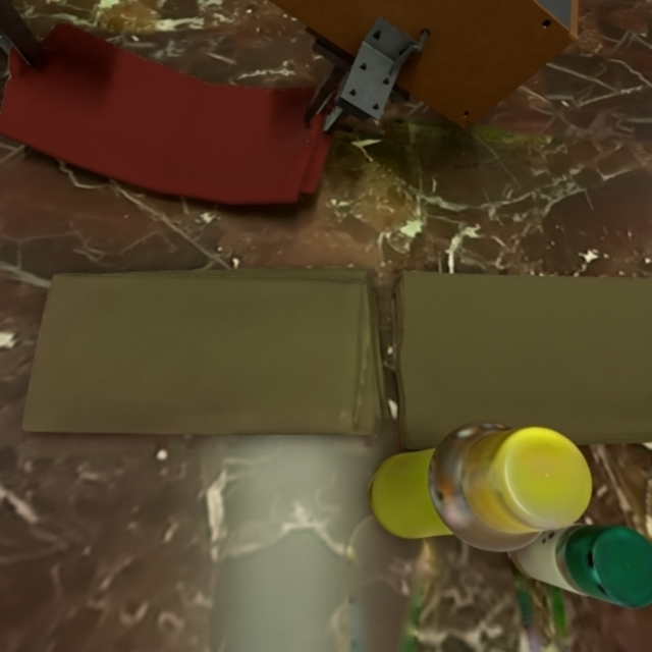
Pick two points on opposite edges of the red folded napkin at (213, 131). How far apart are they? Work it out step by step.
Real span ≈ 25.1 cm
Opposite edges: (6, 84), (325, 157)
Span in pixels = √((325 − 6)² + (157 − 84)²) = 327 px
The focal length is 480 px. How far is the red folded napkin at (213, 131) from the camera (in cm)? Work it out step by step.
Depth = focal length × real span ÷ span in pixels = 480 × 25.1 ÷ 327 = 36.8 cm
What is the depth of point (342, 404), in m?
0.34
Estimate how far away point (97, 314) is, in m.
0.35
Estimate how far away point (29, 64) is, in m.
0.37
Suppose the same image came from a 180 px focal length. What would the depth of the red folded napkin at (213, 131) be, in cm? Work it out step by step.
Depth = focal length × real span ÷ span in pixels = 180 × 25.1 ÷ 327 = 13.8 cm
